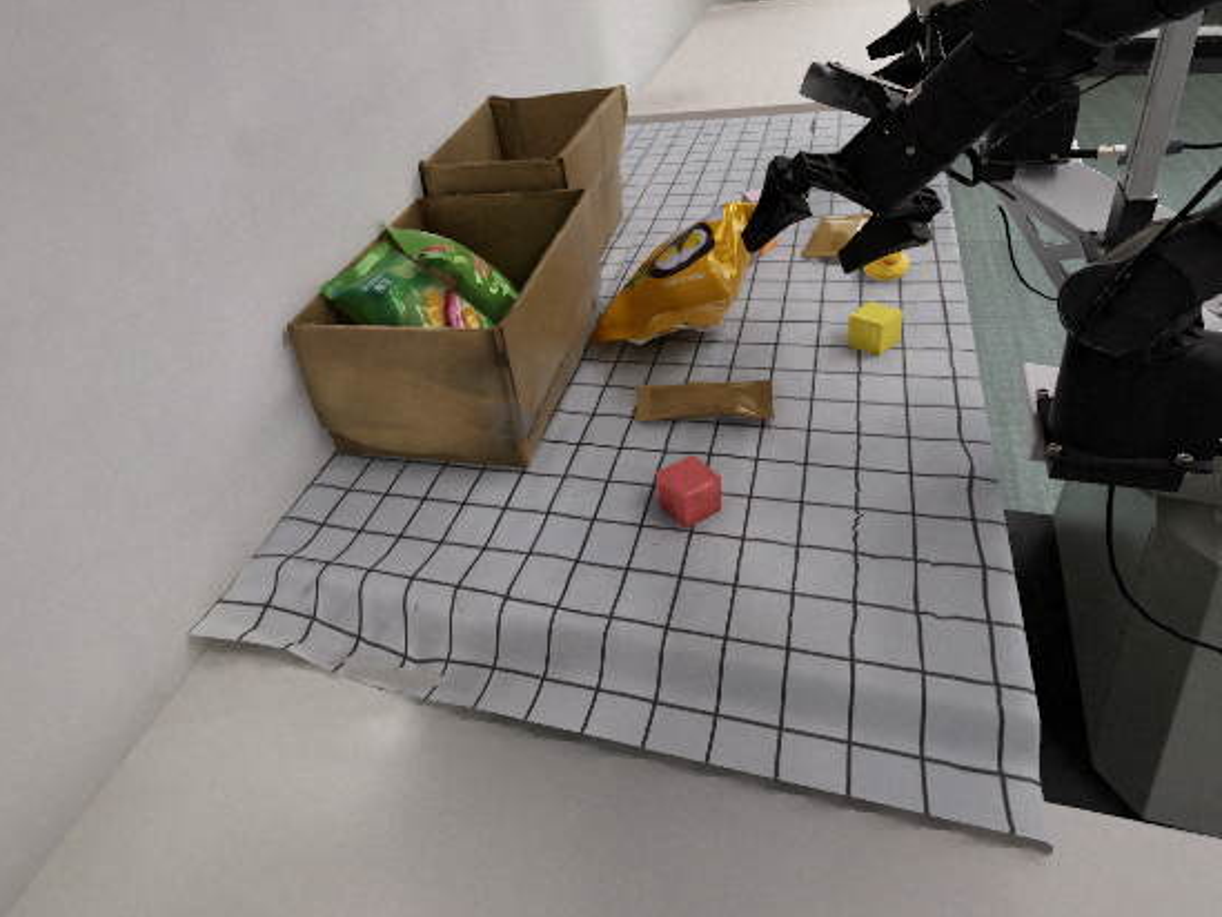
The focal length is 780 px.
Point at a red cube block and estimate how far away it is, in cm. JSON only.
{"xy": [682, 486], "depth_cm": 60.4}
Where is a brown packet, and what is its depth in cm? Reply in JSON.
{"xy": [686, 397], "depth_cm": 72.7}
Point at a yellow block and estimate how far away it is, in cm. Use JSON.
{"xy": [869, 326], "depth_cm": 75.3}
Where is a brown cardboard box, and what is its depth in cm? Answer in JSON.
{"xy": [366, 392], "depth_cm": 71.2}
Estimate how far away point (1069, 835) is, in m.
0.416
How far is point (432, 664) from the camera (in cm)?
58.6
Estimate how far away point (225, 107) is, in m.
0.622
